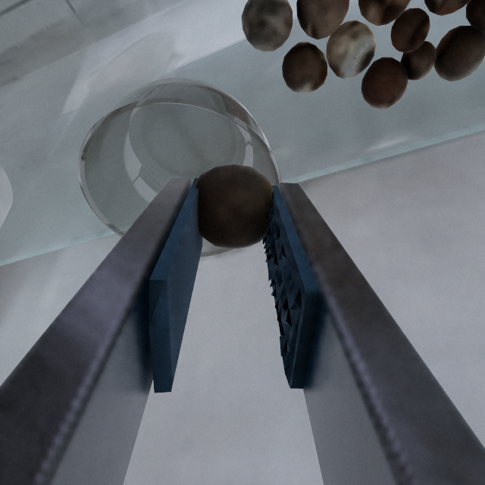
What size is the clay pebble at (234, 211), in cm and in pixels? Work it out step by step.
Real span ~ 2.1 cm
Opposite edges: (234, 164), (234, 248)
Span in pixels = 248 - 164 = 84 px
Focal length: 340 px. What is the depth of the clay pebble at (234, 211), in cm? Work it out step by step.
Distance from the camera = focal length * real span / span in pixels = 340 * 2.1 / 84 = 8.5 cm
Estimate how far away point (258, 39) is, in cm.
14.7
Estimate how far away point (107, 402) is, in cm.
3.2
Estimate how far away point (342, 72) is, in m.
0.158
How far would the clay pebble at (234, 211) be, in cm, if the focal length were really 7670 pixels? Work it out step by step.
Distance from the camera = focal length * real span / span in pixels = 7670 * 2.1 / 84 = 191.8 cm
